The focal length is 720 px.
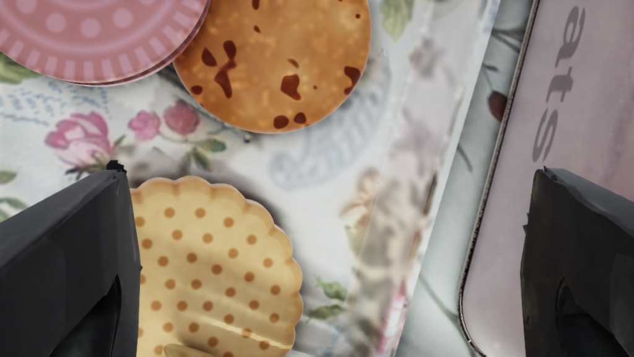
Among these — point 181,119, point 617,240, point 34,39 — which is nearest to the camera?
point 617,240

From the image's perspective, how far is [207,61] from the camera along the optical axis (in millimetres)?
142

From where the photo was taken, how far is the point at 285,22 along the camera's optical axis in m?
0.14

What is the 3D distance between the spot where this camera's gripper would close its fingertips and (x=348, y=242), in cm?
7.4

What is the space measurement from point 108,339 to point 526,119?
0.374ft

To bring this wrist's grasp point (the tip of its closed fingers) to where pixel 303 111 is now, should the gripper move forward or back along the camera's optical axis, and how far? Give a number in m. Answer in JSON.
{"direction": "forward", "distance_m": 0.058}

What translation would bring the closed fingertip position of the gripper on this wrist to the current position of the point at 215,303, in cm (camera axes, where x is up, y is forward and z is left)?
(-2.0, 5.7, 2.3)

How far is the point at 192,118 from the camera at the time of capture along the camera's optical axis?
152mm

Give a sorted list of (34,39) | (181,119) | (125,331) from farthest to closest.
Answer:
(181,119) > (34,39) > (125,331)

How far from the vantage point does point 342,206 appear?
163 mm

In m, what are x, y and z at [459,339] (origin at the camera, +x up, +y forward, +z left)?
(-0.040, 0.178, -0.035)

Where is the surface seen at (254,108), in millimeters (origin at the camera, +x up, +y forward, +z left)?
(14, 145, 13)

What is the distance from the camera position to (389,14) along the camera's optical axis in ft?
0.53

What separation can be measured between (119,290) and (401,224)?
0.290 feet

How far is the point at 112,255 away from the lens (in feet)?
0.26

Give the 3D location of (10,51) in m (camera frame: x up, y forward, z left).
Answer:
(0.023, 0.128, 0.055)

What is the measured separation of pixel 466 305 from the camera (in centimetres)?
17.2

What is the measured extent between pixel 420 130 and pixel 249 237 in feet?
0.15

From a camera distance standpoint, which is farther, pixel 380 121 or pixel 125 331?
pixel 380 121

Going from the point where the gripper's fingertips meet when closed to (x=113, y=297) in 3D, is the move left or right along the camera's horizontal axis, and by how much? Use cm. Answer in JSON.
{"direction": "left", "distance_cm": 2.5}

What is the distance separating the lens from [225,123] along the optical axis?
0.15m

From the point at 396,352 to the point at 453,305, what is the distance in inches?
0.72

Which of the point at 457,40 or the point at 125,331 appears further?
the point at 457,40

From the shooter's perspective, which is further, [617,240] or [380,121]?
[380,121]

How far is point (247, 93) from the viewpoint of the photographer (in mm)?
143

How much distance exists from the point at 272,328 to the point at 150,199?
37 millimetres

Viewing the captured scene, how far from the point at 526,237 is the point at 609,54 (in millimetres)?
64
